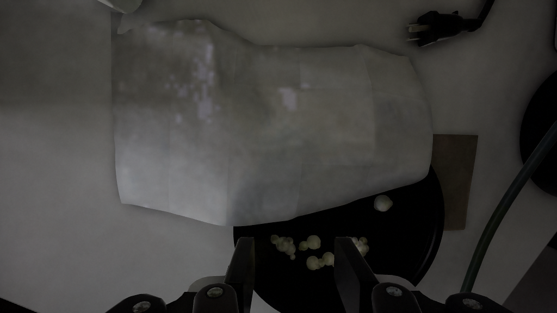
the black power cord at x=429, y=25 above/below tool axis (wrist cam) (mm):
up 145
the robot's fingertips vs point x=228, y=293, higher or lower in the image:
higher
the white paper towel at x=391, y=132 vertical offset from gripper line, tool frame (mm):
up 51
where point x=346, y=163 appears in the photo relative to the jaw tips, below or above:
above
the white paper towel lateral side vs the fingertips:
right
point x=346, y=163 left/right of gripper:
right
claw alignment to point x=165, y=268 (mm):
left 124, down 91
